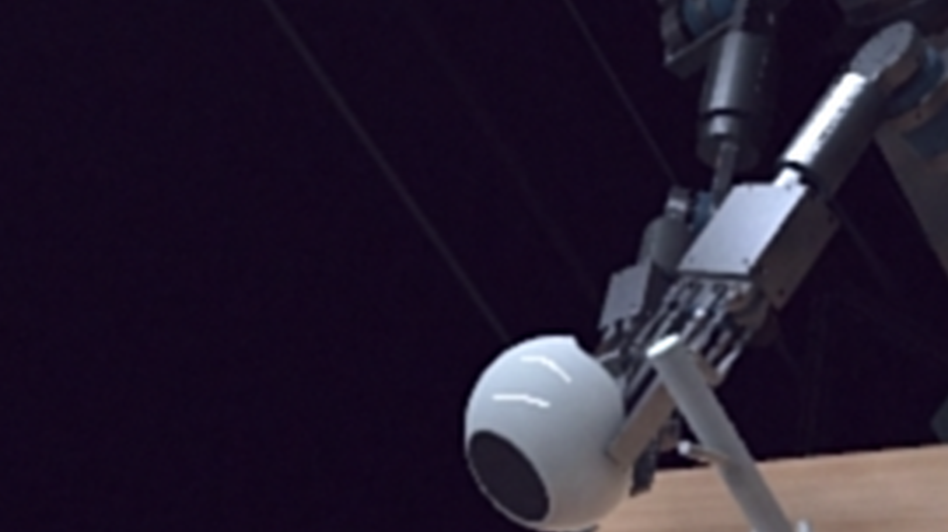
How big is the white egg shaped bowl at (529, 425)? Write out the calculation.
Physical span ≈ 13.2 cm
Edge pixels: (534, 339), (558, 531)
Span in pixels = √((558 - 534)² + (531 - 339)²) = 193 px
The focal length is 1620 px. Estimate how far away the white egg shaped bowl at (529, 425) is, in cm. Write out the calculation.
Depth = focal length · physical span / span in pixels = 1620 · 13.2 / 193 = 110.8 cm
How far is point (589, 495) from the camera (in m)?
1.090
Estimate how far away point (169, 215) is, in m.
2.280
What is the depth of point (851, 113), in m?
1.151
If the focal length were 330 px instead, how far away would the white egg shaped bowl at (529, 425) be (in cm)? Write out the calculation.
Depth = focal length · physical span / span in pixels = 330 · 13.2 / 193 = 22.6 cm
